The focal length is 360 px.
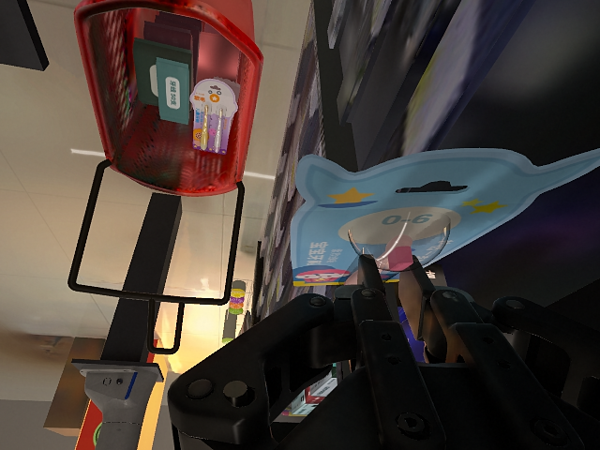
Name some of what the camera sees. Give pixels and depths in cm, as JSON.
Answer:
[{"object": "teal rectangular package", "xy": [172, 110], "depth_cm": 89.5}]

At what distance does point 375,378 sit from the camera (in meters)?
0.08

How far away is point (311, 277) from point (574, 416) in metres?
0.17

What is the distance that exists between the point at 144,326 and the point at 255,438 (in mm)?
1228

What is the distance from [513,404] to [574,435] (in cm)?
1.0

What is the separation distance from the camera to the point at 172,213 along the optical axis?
143.8 cm

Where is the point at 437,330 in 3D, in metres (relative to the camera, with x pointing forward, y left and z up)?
(0.122, -0.047, -0.036)

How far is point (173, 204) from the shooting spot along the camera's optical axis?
1462mm

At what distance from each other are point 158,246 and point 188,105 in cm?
63.9

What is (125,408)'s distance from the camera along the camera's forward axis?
40.50 inches

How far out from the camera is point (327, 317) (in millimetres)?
115

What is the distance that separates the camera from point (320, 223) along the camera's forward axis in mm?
136

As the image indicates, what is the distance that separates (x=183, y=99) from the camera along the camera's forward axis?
871 millimetres

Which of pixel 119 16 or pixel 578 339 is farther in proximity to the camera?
pixel 119 16

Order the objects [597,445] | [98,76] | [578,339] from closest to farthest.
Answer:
[597,445] < [578,339] < [98,76]

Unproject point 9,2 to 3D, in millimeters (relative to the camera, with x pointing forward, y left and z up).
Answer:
(265, 213, 164)

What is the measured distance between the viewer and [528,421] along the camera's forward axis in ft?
0.23

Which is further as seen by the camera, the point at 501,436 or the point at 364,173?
the point at 364,173
